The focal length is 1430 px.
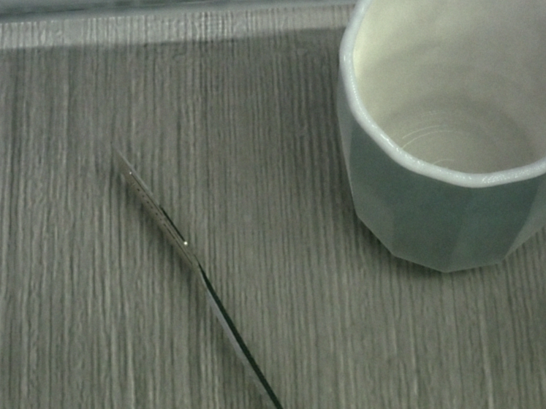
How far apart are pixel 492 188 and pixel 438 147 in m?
0.116

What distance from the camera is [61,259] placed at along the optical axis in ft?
1.762

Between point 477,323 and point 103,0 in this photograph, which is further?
point 103,0

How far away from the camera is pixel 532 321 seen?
1.719 ft

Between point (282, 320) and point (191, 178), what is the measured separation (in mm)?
66

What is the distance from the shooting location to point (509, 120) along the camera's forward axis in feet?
1.759

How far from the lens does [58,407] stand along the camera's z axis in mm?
517

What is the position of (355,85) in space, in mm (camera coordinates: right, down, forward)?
(25, -36, 435)

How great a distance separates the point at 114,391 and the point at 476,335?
0.437ft

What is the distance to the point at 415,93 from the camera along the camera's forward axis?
0.534 meters

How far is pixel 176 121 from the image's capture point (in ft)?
1.824

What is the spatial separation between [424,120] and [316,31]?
0.196ft

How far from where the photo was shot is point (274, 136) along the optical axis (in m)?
0.553

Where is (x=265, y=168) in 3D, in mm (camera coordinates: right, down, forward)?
(-3, -14, 548)

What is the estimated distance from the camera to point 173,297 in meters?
0.531

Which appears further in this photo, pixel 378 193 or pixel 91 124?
pixel 91 124

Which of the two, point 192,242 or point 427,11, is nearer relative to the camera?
point 427,11

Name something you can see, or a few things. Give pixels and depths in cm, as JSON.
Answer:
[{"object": "grey blue mug", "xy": [454, 101], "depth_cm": 54.1}]
